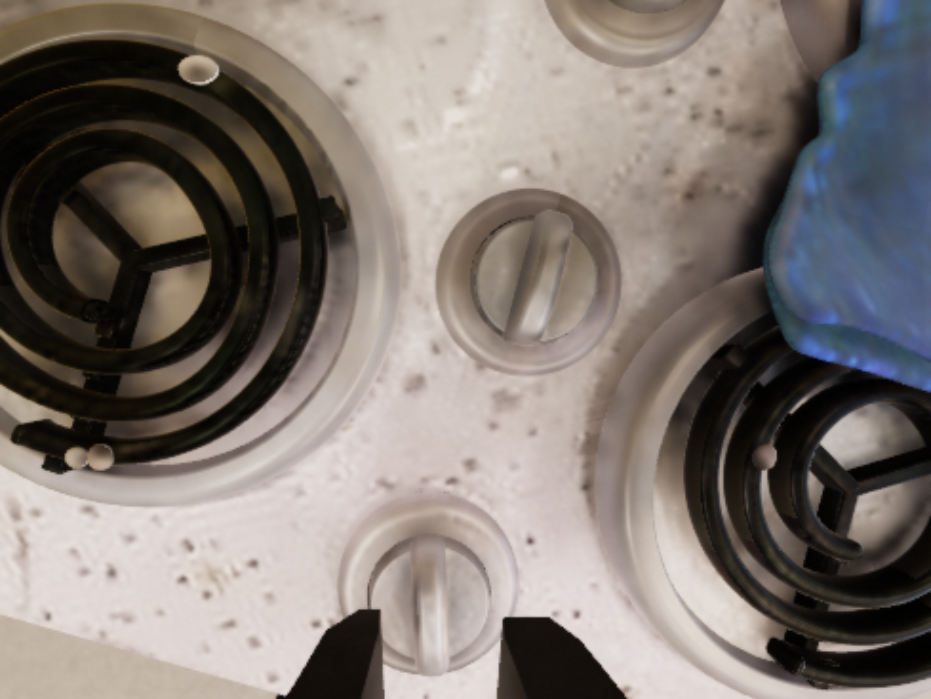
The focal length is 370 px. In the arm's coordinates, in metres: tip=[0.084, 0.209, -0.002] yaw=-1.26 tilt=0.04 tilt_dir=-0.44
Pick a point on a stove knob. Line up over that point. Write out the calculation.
Stove knob: at (427, 574)
Spot straight below the gripper: (438, 616)
Offset right in the image ≈ -0.003 m
Offset up in the image ≈ 0.009 m
Image right, in the arm's axes = (cos(yaw), sin(yaw)) = (cos(-1.26), sin(-1.26)) = (0.306, -0.952)
Image up, in the arm's axes = (-sin(yaw), cos(yaw)) = (0.952, 0.306)
Move = offset right × image right + offset up × image up = -0.003 × (0.306, -0.952) + 0.009 × (0.952, 0.306) = (0.008, 0.006) m
Goal = tip + move = (0.084, 0.209) + (0.008, 0.006) = (0.092, 0.215) m
Length of the move = √(0.008² + 0.006²) = 0.010 m
Lined up already (within 0.02 m)? 0.010 < 0.02, so yes
